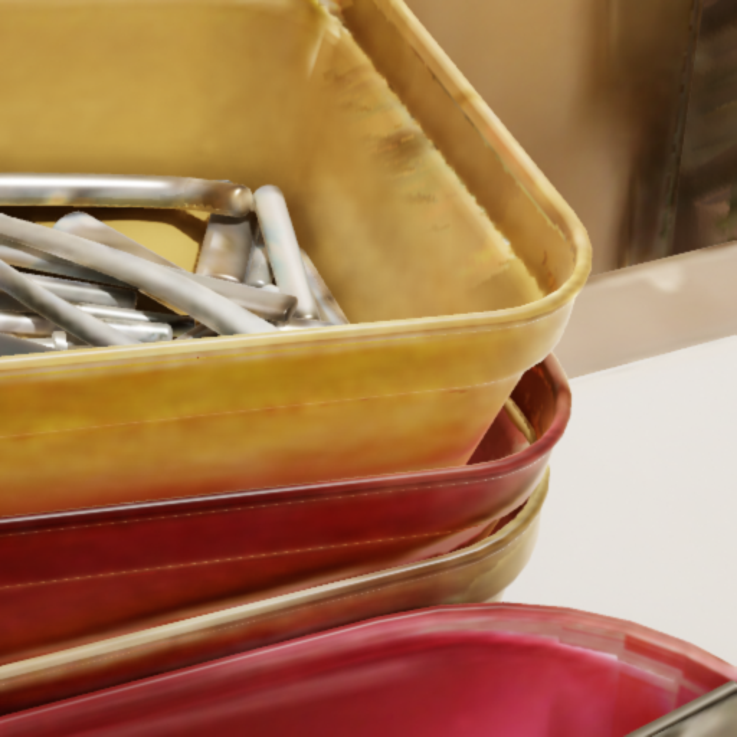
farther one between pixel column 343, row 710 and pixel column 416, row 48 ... Pixel column 416, row 48
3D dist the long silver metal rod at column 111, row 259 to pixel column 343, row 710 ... 5 inches
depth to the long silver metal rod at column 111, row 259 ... 17 inches
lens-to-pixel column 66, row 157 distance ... 19 inches
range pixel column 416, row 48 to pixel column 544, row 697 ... 6 inches
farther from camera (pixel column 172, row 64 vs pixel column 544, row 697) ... Pixel column 172, row 64
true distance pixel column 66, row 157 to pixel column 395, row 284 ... 4 inches
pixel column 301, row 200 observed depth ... 19 inches
